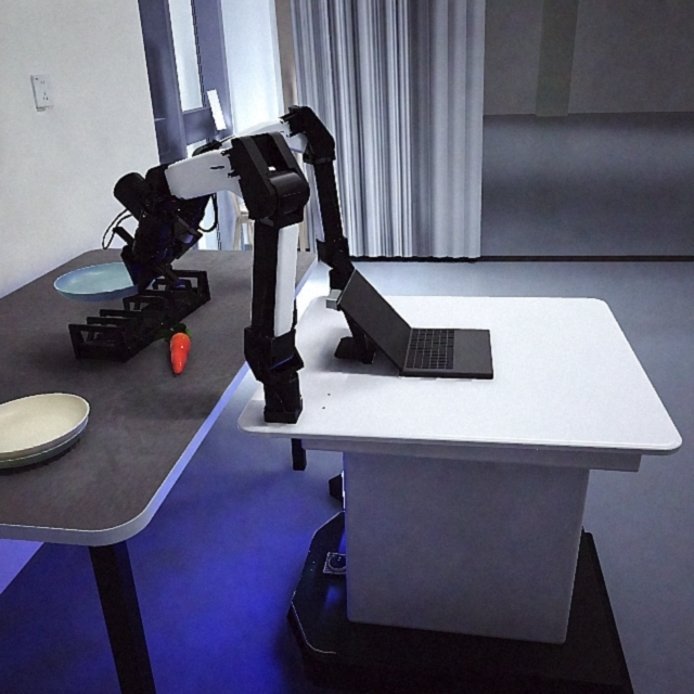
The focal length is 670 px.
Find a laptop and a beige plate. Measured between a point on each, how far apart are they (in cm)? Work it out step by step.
Laptop: pixel (408, 341), depth: about 139.8 cm
Beige plate: pixel (50, 414), depth: about 115.4 cm
Gap across the image: about 64.8 cm
Depth gap = 139.8 - 115.4 = 24.4 cm
Straight-line distance = sqrt(gap across the image^2 + depth gap^2) = sqrt(64.8^2 + 24.4^2) = 69.2 cm
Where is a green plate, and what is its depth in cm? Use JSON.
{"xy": [26, 462], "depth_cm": 101.3}
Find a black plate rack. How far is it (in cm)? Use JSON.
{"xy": [108, 339], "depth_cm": 145.3}
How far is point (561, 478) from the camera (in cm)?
127.7
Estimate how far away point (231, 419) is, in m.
2.68
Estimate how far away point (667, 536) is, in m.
1.97
